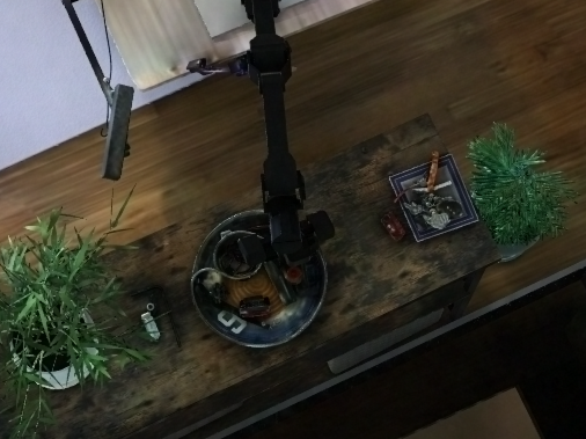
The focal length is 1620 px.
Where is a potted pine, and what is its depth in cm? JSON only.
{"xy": [515, 222], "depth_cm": 371.0}
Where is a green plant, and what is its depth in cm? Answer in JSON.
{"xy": [67, 339], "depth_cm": 289.2}
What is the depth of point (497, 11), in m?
4.322
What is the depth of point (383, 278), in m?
3.334
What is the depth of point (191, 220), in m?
3.351
